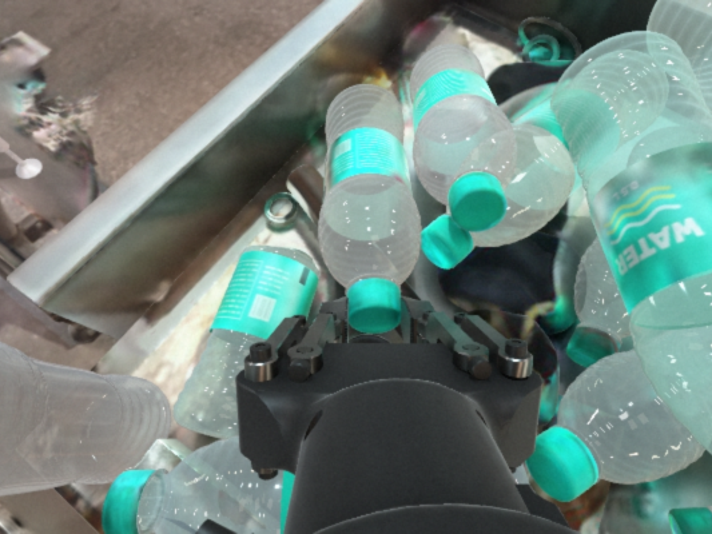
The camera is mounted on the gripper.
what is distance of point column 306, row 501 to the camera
7.0 centimetres
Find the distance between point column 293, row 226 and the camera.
34.2 centimetres
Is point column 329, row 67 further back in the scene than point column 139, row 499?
yes
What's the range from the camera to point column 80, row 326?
123.7 centimetres
